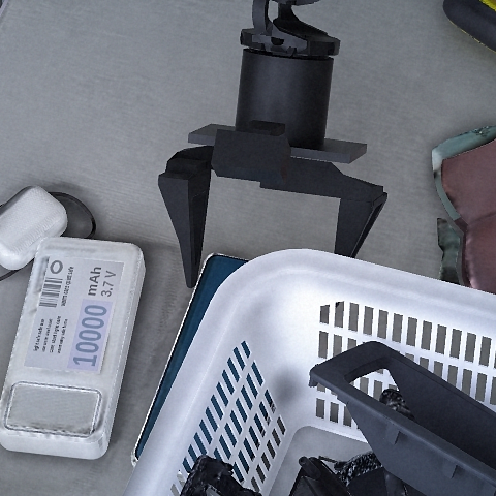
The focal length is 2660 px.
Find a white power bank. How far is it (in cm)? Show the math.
Position in the image: (83, 364)
Opposite edges: (16, 335), (126, 359)
Span in pixels = √((126 − 16)² + (359 − 335)²) = 113 px
True span ≈ 7.2 cm
Depth = focal length × true span / span in pixels = 2660 × 7.2 / 113 = 169.5 cm
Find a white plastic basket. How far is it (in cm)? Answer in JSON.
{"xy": [280, 297], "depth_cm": 158.4}
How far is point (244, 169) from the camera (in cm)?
157.1
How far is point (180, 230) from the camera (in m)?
1.665
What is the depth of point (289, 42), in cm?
161.9
